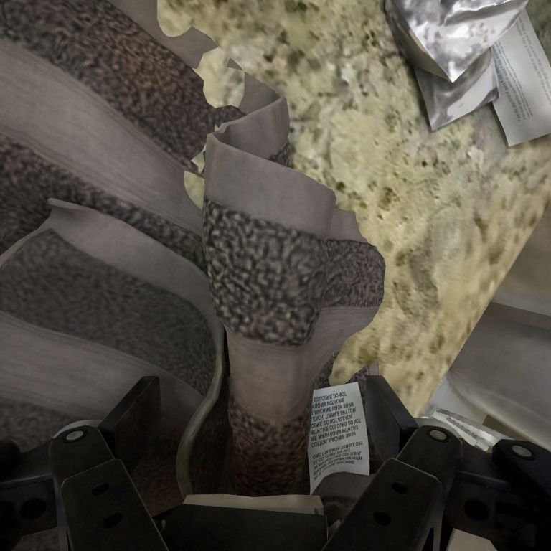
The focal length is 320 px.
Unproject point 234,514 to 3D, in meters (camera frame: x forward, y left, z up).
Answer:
(0.067, 0.008, -0.050)

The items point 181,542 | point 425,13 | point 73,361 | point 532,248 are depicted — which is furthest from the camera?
point 532,248

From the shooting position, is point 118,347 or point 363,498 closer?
point 363,498

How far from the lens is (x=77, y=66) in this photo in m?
0.123

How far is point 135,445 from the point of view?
108 millimetres

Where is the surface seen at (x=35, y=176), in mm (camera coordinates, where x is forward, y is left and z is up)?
(123, 93, 38)

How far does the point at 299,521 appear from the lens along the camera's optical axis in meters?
0.065

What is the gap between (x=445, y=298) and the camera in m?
0.223

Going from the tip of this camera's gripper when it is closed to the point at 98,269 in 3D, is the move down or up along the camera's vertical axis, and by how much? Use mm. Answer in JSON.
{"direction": "up", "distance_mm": 51}

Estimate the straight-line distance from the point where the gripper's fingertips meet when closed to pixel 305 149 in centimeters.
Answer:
12.2

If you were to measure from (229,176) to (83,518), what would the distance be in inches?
3.32

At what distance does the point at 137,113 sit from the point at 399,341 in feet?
0.653

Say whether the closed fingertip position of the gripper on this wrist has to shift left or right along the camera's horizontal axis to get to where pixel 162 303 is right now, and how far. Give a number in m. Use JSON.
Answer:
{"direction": "left", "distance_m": 0.045}

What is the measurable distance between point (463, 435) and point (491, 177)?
34.33 inches

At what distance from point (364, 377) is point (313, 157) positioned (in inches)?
5.50

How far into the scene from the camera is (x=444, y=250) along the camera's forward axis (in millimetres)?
216

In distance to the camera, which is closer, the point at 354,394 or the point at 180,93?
the point at 180,93

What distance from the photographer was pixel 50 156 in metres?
0.124

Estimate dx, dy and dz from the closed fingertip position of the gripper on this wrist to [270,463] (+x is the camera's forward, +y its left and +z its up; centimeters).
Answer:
(-2.3, -0.3, -2.3)

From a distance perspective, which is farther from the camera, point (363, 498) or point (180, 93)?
point (180, 93)

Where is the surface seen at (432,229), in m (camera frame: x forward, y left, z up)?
(0.210, -0.104, 0.030)

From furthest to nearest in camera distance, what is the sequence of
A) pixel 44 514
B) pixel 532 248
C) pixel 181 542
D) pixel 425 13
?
pixel 532 248 → pixel 425 13 → pixel 44 514 → pixel 181 542

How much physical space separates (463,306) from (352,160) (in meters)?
0.136

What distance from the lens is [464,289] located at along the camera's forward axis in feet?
0.749

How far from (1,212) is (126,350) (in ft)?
0.247

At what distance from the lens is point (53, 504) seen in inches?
3.21

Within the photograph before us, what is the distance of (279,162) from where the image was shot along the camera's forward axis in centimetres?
13.2
